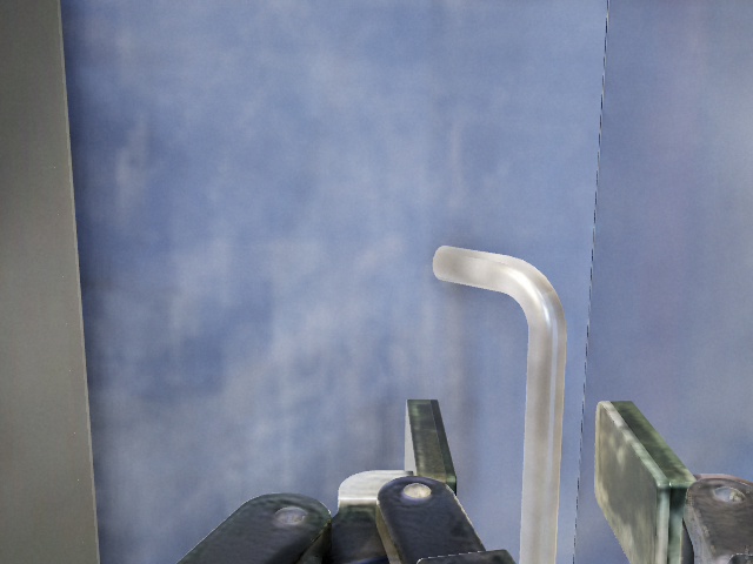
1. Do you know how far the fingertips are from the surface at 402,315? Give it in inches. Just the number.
1.4
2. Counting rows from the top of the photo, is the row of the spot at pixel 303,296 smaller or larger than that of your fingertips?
smaller
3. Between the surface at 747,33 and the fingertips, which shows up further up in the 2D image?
the surface at 747,33
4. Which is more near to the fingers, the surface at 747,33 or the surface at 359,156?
surface at 359,156
